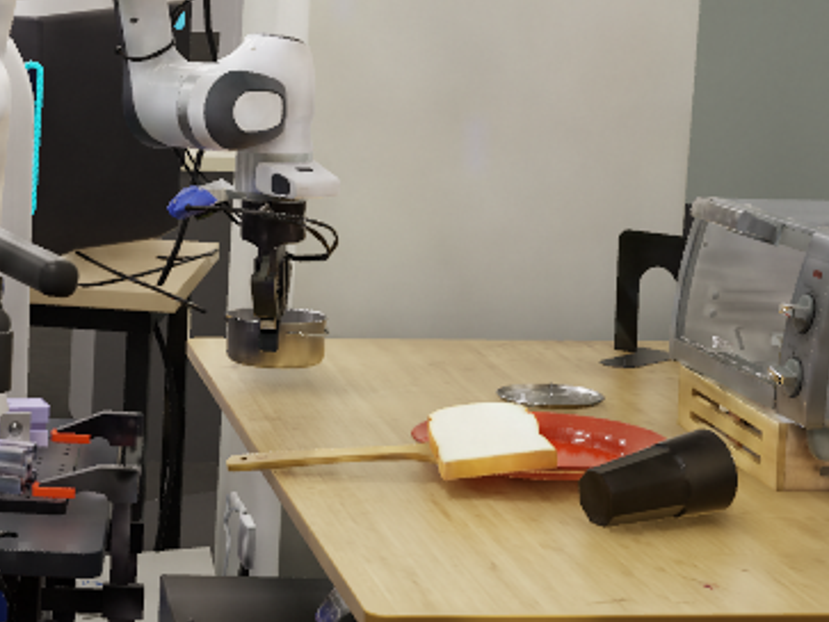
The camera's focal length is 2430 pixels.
What's the grasp width for the black cup at pixel (x=677, y=463)?
1. 0.07 metres
2. 0.12 metres
Answer: 1.
What is the longest measurement of the black cup at pixel (x=677, y=463)?
1. 0.10 metres
2. 0.07 metres
3. 0.21 metres
4. 0.14 metres
Answer: 4.
Estimate how far from the lens the silver pot at pixel (x=243, y=339) is.
1. 7.33 metres
2. 1.71 metres
3. 2.78 metres
4. 4.52 metres
Answer: 3.
